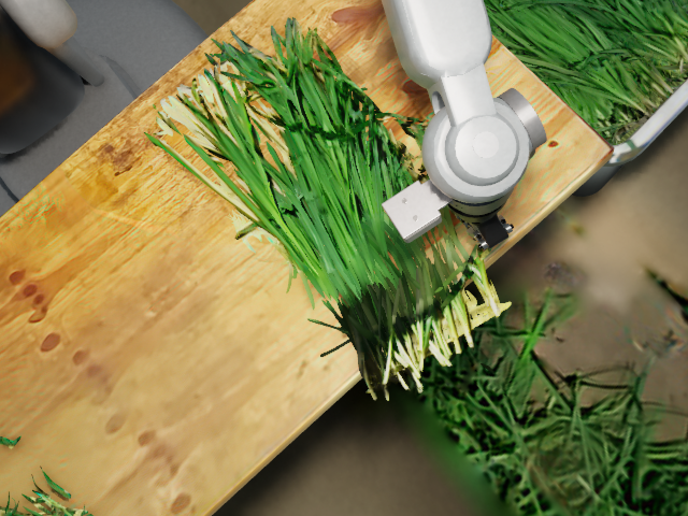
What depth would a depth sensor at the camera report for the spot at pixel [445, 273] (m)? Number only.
1.152

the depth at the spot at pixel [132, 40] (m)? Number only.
1.653

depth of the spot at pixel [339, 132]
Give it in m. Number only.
1.190

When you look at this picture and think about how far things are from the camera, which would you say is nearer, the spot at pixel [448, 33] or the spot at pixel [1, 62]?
spot at pixel [448, 33]

